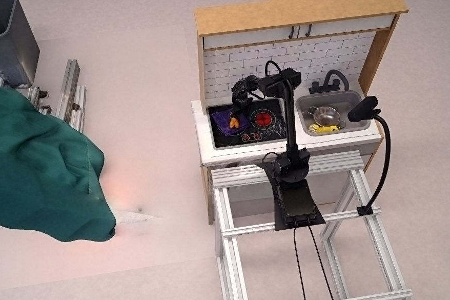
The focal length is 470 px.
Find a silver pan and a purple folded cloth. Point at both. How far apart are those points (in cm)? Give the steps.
Silver pan: pixel (325, 113), depth ≈ 177.5 cm
Purple folded cloth: pixel (219, 118), depth ≈ 169.0 cm
Difference in the image plane ≈ 40.0 cm
Depth difference = 177.5 − 169.0 = 8.5 cm
Straight-line distance = √(difference in the image plane² + depth difference²) = √(40.0² + 8.5²) = 40.9 cm
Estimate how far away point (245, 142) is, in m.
1.65
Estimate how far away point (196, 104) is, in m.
1.74
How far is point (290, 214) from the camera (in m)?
1.38
